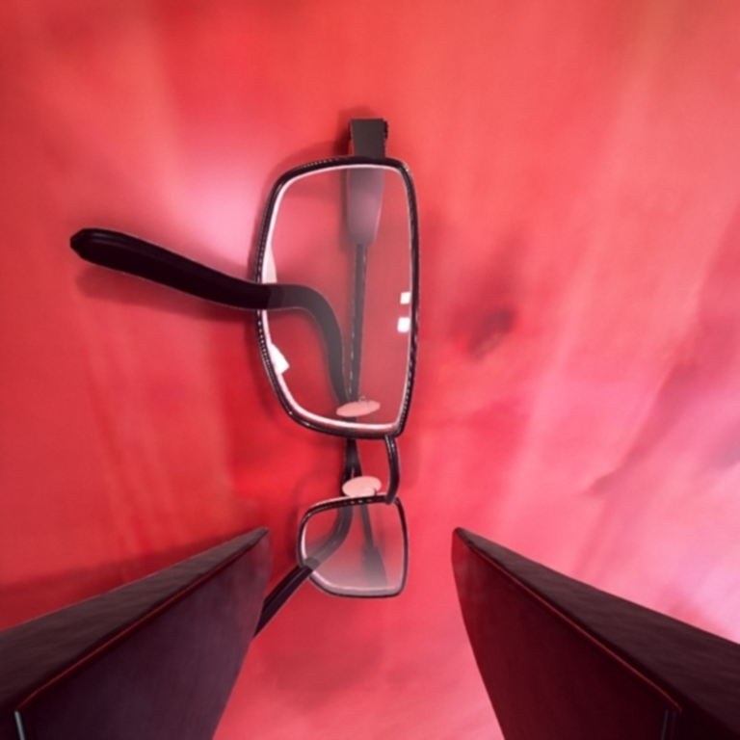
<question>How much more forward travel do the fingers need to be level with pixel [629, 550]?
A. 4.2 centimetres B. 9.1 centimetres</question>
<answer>B</answer>
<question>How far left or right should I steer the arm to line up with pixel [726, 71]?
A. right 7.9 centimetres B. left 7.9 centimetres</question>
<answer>A</answer>
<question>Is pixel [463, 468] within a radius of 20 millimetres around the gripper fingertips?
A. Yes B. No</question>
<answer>B</answer>
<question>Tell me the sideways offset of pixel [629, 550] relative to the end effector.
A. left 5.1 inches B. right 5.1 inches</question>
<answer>B</answer>
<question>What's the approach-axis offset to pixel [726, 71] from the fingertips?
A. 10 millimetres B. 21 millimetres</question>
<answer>A</answer>
